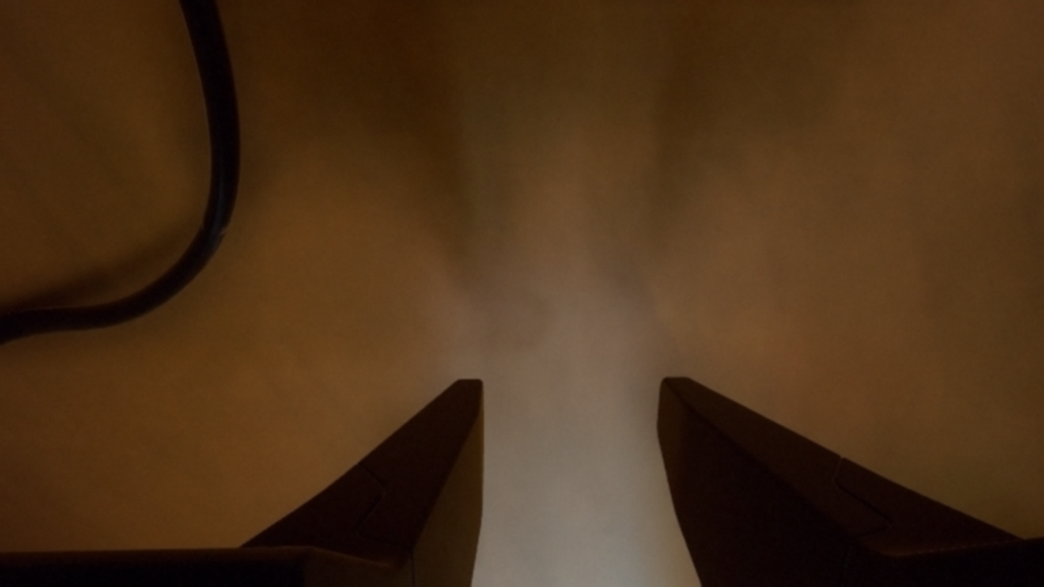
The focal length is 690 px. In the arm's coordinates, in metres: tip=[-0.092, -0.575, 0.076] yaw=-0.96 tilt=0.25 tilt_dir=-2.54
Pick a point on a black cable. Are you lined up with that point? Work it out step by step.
Black cable: pixel (21, 326)
Where the gripper would land: (562, 338)
Error right in the image ~ -0.092 m
Error up in the image ~ 0.007 m
Image right, in the arm's axes = (cos(yaw), sin(yaw)) = (cos(-0.96), sin(-0.96)) = (0.574, -0.819)
Image up, in the arm's axes = (-sin(yaw), cos(yaw)) = (0.819, 0.574)
Move = error right * image right + error up * image up = -0.092 * (0.574, -0.819) + 0.007 * (0.819, 0.574) = (-0.047, 0.079) m
New position = tip + move = (-0.092, -0.575) + (-0.047, 0.079) = (-0.139, -0.496) m
Length of the move = sqrt((-0.047)**2 + 0.079**2) = 0.092 m
Lined up (within 0.02 m)? 0.092 >= 0.02, so no
